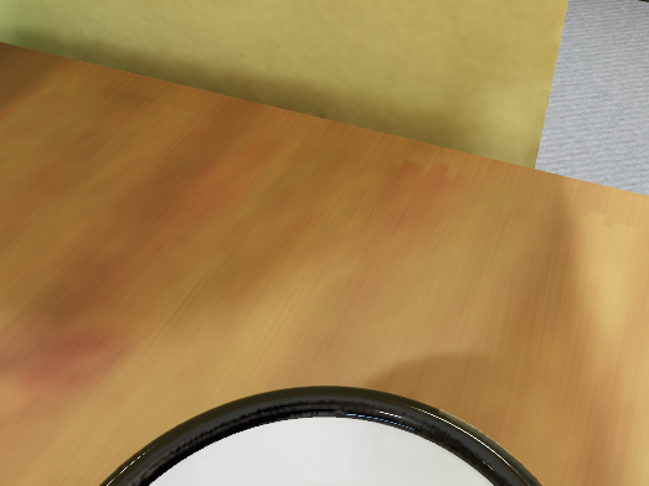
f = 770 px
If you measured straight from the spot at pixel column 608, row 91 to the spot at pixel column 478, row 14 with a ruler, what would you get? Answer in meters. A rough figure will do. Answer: Approx. 1.43 meters.
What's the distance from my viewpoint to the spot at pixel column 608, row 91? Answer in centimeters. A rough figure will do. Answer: Approx. 161 centimeters.
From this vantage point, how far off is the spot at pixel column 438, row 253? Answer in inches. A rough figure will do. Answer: Approx. 11 inches.
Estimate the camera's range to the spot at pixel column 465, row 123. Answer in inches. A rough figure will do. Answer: Approx. 14 inches.
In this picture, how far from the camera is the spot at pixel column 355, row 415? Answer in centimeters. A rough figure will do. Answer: Approx. 14 centimeters.
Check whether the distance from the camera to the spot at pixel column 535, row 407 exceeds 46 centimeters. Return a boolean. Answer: False
